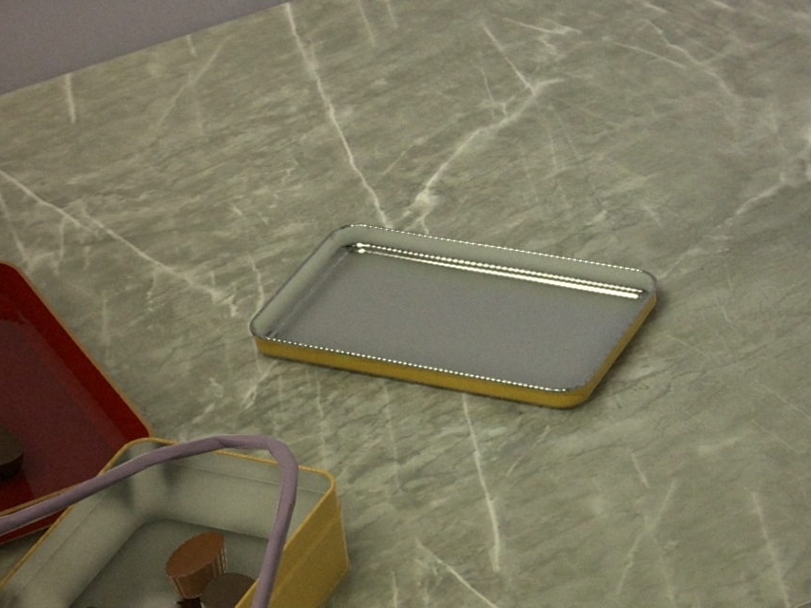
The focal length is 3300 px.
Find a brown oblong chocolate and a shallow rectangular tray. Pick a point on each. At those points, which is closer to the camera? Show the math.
Brown oblong chocolate: pixel (205, 548), depth ≈ 156.5 cm
Shallow rectangular tray: pixel (385, 304), depth ≈ 177.0 cm
Depths: 156.5 < 177.0
Closer to the camera: brown oblong chocolate
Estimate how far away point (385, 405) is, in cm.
168.9
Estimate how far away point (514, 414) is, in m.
1.67
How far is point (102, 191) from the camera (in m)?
1.90
